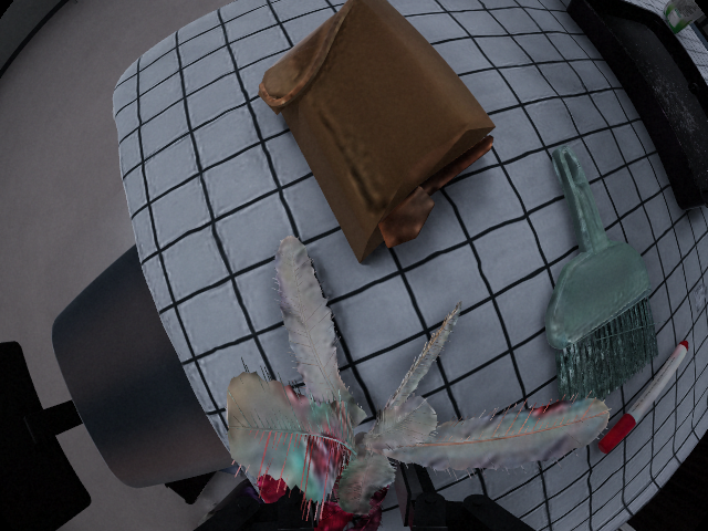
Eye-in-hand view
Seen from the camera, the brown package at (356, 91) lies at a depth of 130 millimeters.
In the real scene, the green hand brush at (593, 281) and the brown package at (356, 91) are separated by 190 millimeters, point to point.
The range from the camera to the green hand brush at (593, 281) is 156 millimeters.
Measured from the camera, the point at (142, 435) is 392 millimeters away.
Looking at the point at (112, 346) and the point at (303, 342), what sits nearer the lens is the point at (303, 342).
